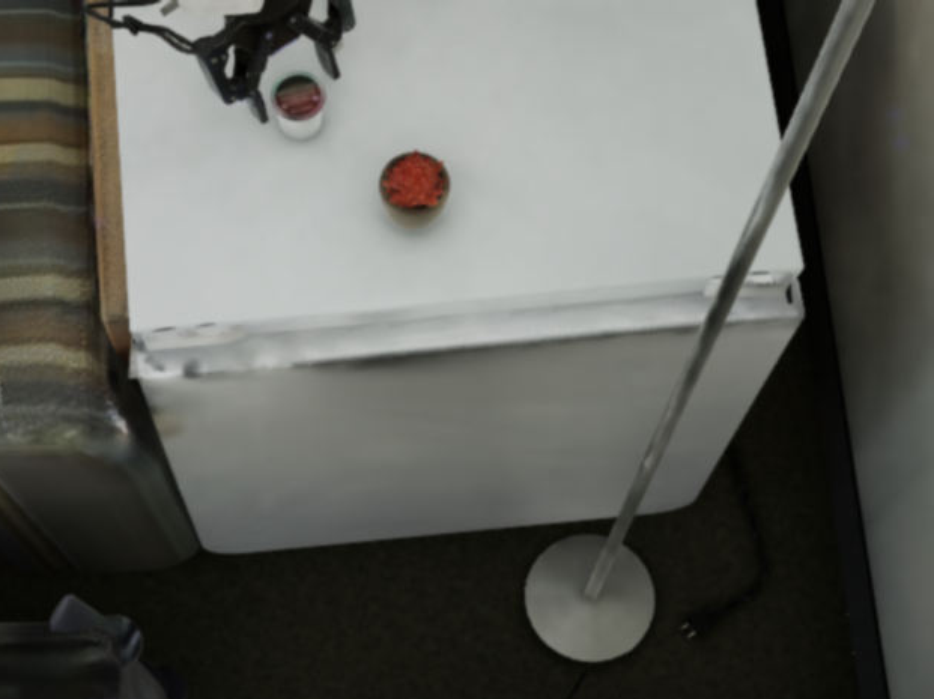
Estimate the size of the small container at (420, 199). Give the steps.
True size ~ 6.6 cm
Opposite edges: (403, 153), (427, 225)
Size in pixels = sqrt((427 - 403)**2 + (225 - 153)**2) = 76 px
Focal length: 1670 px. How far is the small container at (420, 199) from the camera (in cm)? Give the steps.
Distance from the camera = focal length * true size / size in pixels = 1670 * 6.6 / 76 = 145.0 cm
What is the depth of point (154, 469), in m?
1.649
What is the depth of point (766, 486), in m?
2.119
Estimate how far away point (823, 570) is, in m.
2.086
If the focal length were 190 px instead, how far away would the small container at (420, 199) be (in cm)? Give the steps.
Distance from the camera = focal length * true size / size in pixels = 190 * 6.6 / 76 = 16.5 cm
